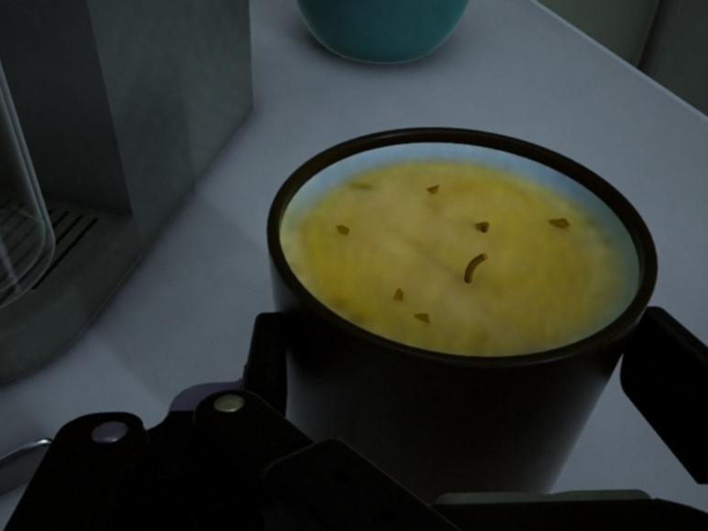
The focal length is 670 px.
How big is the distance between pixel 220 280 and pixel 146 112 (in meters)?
0.086

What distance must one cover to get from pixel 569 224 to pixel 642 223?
0.016 meters

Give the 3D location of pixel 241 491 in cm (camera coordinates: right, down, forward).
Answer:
(-1.8, 3.7, 11.0)

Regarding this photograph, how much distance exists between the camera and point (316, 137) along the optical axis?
16.74 inches

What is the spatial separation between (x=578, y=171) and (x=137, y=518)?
13.3 cm

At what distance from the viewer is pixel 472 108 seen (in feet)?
1.509

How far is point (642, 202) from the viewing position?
386 millimetres

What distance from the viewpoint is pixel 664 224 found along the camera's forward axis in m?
0.372

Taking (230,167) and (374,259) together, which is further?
(230,167)

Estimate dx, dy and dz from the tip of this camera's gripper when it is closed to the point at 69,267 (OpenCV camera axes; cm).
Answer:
(-14.7, -1.5, 12.1)

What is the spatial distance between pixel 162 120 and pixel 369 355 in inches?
9.25

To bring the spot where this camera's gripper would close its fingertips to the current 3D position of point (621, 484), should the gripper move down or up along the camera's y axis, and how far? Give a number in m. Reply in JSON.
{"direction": "down", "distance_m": 0.066}

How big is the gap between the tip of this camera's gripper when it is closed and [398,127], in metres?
0.290

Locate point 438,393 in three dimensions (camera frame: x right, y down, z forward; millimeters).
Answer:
(16, 25, 130)

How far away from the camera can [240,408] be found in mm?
108

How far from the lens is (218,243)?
0.346 metres

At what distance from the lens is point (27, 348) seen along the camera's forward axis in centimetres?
27.0

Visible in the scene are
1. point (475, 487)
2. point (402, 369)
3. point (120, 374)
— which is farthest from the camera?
point (120, 374)

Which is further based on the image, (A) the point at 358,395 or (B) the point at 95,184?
(B) the point at 95,184

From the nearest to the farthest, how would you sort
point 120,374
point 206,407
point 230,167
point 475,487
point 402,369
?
point 206,407
point 402,369
point 475,487
point 120,374
point 230,167

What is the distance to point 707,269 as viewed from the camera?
1.133 ft

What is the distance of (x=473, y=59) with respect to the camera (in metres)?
0.516

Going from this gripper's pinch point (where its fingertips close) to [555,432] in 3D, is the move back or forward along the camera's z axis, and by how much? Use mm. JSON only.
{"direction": "back", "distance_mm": 19}

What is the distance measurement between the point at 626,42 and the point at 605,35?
0.163ft

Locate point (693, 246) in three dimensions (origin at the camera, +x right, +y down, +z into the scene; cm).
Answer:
(17.9, -1.0, 35.9)

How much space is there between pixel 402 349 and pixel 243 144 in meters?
0.314

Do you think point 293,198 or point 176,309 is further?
point 176,309
